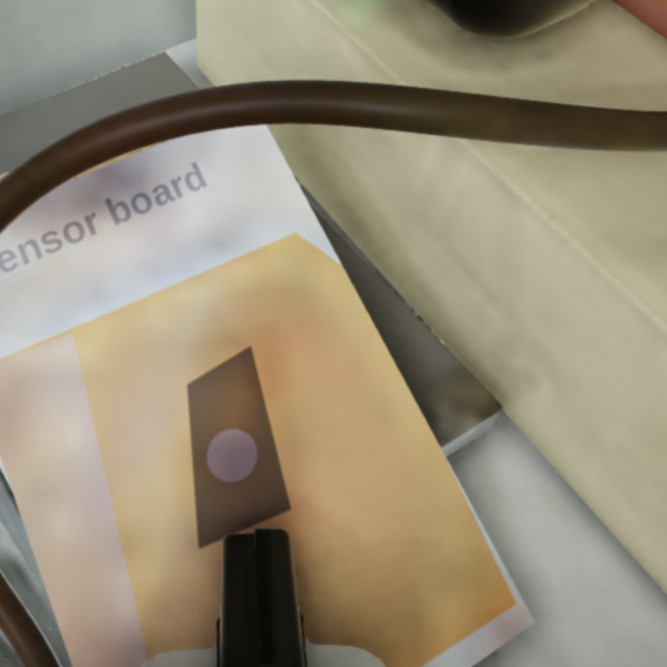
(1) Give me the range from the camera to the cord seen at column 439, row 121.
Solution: around 0.119 meters
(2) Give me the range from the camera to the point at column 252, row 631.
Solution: around 0.127 meters
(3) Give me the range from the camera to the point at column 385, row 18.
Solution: around 0.201 meters
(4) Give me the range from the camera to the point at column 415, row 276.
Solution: around 0.223 meters
